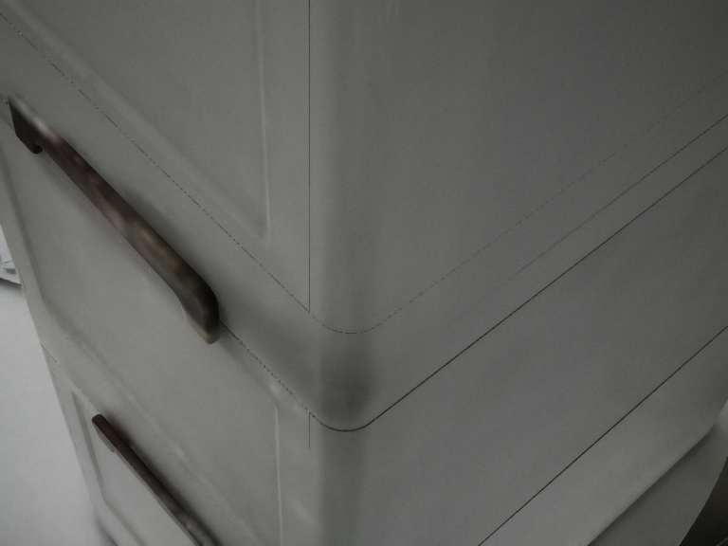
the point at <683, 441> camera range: 38.5 inches.
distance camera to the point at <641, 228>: 20.1 inches.
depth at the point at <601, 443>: 29.3 inches.
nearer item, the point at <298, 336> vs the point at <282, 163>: The point at <282, 163>.
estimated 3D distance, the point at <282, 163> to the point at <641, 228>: 8.9 inches.
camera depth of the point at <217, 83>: 13.7 inches.
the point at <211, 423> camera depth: 21.8 inches.
